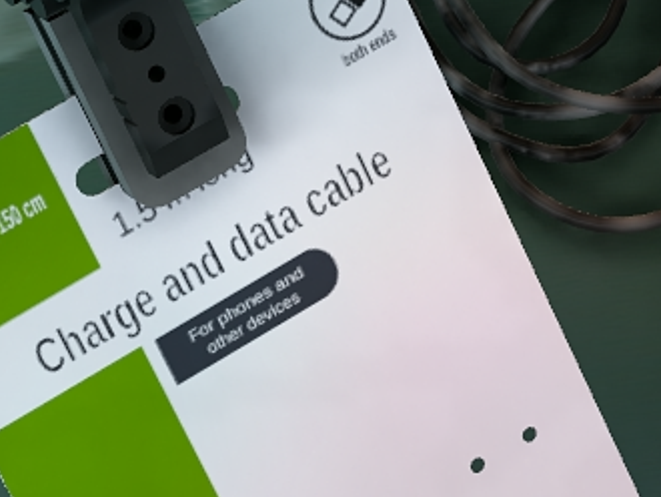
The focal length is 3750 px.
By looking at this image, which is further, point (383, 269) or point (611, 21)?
point (611, 21)

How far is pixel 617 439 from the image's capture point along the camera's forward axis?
78.0 centimetres

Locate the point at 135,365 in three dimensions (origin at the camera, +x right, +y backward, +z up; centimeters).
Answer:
(-3.3, -63.6, -2.0)

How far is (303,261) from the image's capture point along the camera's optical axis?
25.34 inches

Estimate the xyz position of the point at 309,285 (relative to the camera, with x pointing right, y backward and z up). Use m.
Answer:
(-0.004, -0.645, -0.006)

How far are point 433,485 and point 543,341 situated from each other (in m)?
0.032

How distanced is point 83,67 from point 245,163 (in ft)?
0.120

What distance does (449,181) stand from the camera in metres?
0.651

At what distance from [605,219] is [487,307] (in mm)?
139

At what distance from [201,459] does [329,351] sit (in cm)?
2.9

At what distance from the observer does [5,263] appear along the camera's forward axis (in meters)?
0.624

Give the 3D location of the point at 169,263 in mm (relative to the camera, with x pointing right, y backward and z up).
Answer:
(-27, -635, -3)

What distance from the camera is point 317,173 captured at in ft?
2.105

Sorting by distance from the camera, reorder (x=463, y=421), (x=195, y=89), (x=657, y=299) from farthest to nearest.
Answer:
(x=657, y=299)
(x=463, y=421)
(x=195, y=89)

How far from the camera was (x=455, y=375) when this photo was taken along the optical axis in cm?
65.8

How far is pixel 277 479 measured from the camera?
0.649m

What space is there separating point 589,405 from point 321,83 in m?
0.079

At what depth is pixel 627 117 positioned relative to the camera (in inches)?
31.86

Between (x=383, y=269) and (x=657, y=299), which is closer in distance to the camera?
(x=383, y=269)

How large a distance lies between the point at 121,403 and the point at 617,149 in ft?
0.653

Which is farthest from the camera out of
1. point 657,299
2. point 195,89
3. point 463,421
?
point 657,299

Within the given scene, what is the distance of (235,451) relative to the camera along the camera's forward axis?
2.118 feet
